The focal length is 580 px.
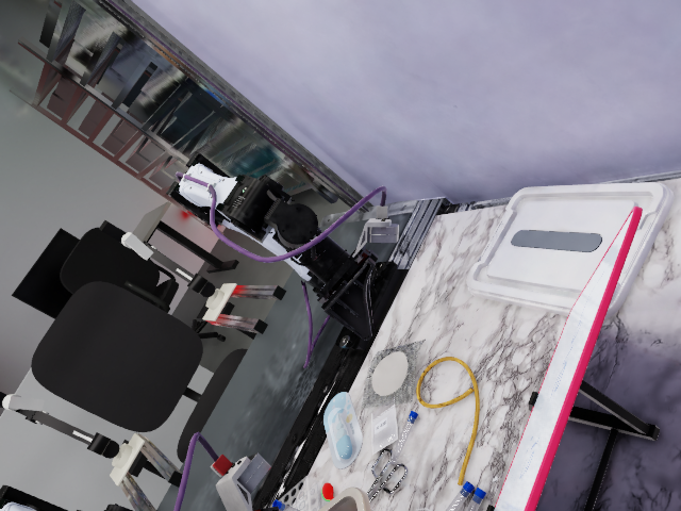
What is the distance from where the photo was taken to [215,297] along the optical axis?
1846mm

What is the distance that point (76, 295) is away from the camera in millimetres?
2231

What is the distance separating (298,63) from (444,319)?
0.55 meters

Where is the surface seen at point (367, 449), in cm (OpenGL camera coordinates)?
(4.5, -32.2, -96.6)

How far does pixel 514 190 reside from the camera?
1.08 m

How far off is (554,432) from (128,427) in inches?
82.91

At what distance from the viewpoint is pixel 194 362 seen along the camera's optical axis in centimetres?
237.1

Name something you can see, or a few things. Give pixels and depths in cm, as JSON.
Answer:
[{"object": "small clear plastic bag", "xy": [381, 437], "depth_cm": 94.4}, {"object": "whiteboard", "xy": [545, 433], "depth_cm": 49.0}, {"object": "yellow rubber tube", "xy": [419, 381], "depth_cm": 95.4}, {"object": "grey wire gauze", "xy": [385, 371], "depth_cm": 102.7}]

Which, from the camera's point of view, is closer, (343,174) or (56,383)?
(343,174)

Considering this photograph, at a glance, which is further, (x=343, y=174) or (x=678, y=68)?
(x=343, y=174)

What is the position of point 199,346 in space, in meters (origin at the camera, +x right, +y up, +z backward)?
(-0.577, -0.373, -2.391)

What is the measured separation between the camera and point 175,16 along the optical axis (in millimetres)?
1187

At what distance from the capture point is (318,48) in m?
1.03

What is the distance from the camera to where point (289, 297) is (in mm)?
1561

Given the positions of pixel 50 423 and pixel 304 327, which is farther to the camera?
pixel 50 423

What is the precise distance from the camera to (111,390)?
2.23 metres

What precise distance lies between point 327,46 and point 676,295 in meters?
0.67

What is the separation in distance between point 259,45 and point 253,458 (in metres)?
0.78
